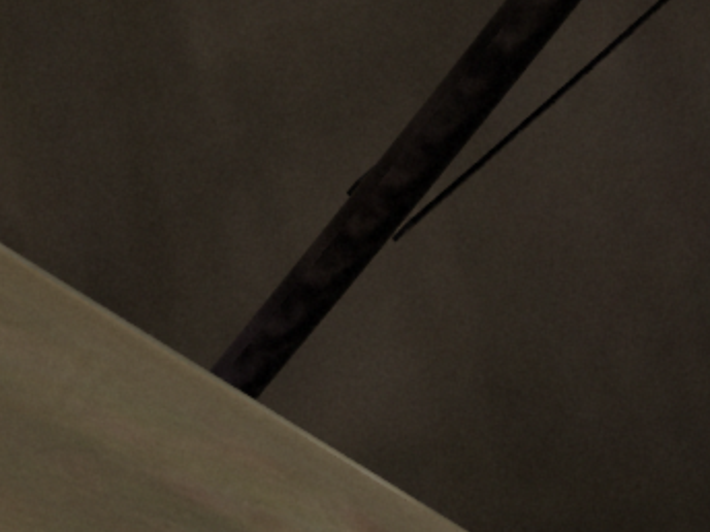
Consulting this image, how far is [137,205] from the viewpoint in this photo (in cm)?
214.9

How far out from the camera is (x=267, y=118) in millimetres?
2152

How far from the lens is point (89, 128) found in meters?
2.151

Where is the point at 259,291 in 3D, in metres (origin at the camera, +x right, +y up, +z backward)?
(-0.029, -0.008, -2.146)

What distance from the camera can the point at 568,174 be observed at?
2.150m

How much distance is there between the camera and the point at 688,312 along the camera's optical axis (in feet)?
7.040

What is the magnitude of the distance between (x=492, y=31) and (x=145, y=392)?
0.465 metres

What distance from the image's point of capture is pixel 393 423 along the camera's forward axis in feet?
7.026

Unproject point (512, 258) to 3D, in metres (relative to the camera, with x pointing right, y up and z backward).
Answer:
(0.047, 0.002, -2.147)

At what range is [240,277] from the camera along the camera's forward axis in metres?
2.146

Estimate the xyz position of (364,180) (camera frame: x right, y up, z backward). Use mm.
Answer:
(3, 24, -1966)

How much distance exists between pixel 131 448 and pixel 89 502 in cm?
1.4

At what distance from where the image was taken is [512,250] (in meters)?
2.147

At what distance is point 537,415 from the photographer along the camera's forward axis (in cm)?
214.2
